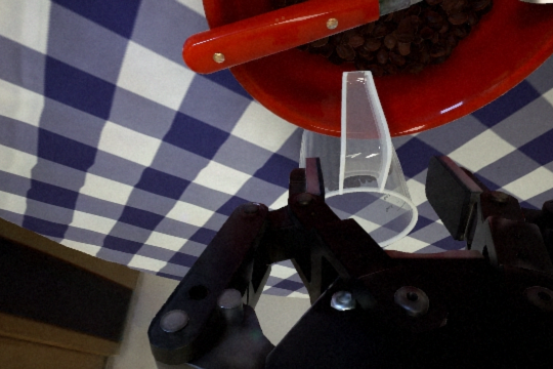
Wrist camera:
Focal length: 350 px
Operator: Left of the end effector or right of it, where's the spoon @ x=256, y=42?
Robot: left
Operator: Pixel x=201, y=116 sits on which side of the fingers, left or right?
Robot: left
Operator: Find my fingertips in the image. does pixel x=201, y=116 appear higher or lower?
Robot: higher
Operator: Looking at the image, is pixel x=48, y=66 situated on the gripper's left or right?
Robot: left
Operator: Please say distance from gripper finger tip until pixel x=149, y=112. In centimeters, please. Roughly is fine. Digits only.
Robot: 18
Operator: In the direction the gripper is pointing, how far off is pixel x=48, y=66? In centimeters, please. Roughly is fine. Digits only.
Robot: 9
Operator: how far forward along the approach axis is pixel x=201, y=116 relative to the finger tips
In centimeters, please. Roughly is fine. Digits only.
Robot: 11
